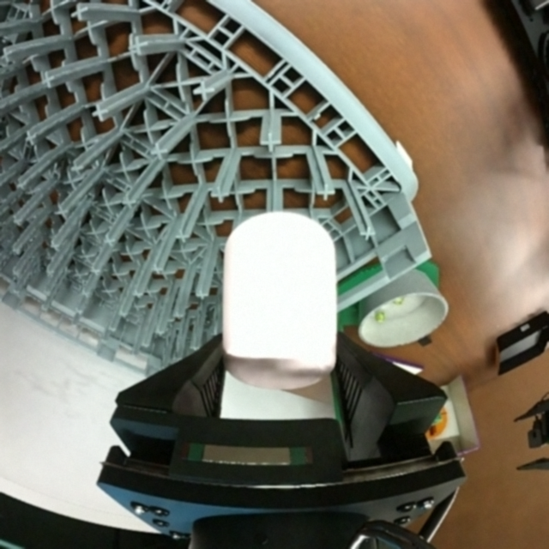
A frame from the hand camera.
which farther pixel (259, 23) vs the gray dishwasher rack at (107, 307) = gray dishwasher rack at (107, 307)
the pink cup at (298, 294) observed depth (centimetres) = 13.2
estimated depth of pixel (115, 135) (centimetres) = 21.0
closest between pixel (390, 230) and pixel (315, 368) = pixel (315, 368)
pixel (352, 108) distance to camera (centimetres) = 20.8
